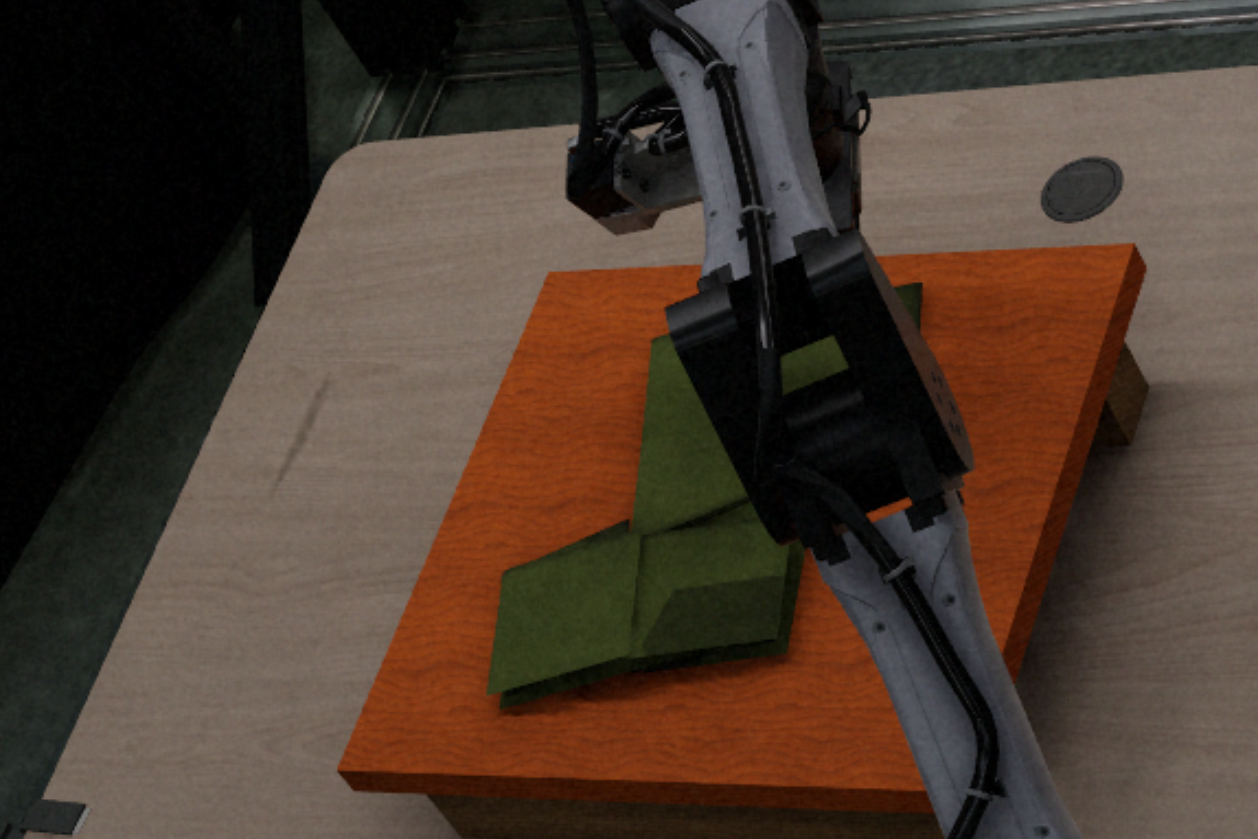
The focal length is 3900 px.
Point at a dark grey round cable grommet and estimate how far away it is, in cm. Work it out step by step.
Position in the image: (1085, 176)
Opposite edges: (1043, 208), (1121, 170)
Apparent span = sqrt((1121 - 1043)**2 + (208 - 170)**2) = 87 px
Physical span ~ 4.8 cm
Distance = focal length * physical span / apparent span = 3900 * 4.8 / 87 = 215.2 cm
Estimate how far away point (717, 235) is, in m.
1.686
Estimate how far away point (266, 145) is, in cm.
345.8
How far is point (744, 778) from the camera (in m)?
1.895
